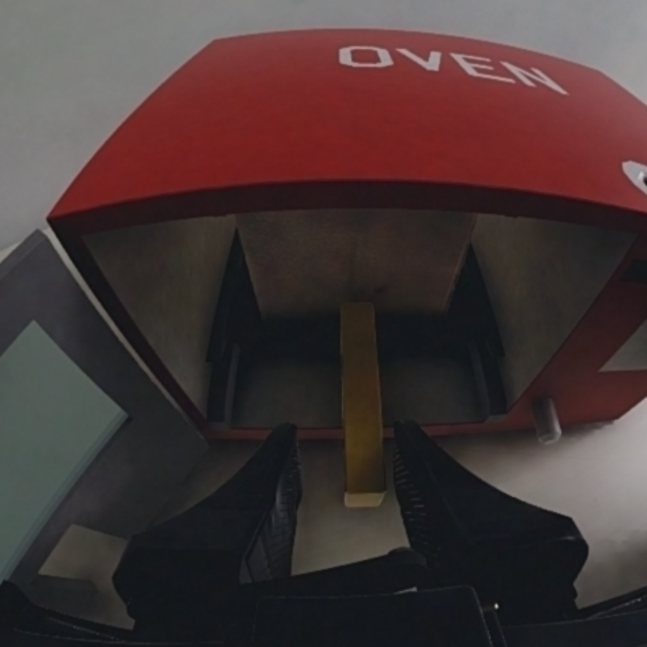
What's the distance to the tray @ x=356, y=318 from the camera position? About 13.7cm
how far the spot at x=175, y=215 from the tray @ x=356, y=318 About 8.3cm
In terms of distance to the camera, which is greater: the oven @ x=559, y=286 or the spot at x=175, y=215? The oven @ x=559, y=286
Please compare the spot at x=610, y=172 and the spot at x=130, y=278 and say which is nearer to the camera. The spot at x=610, y=172
